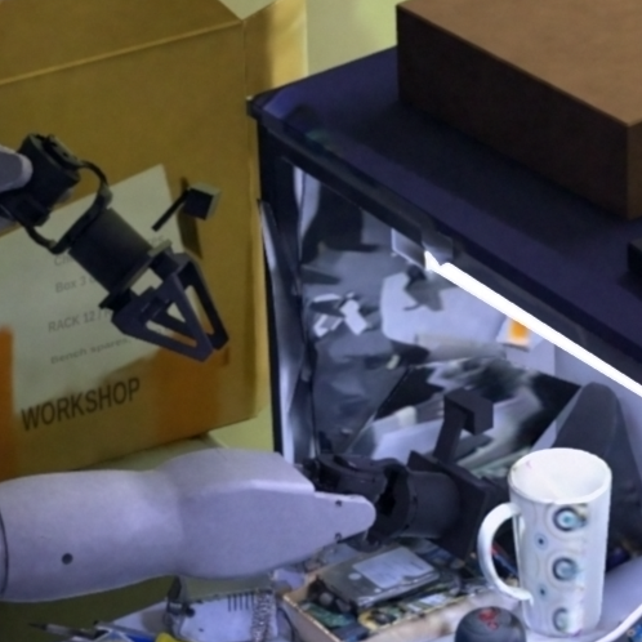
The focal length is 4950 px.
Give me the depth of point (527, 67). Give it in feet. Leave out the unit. 13.4
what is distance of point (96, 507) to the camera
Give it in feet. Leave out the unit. 13.6
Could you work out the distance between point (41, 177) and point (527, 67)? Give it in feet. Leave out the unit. 1.6
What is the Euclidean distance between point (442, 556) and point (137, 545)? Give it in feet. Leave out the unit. 1.2
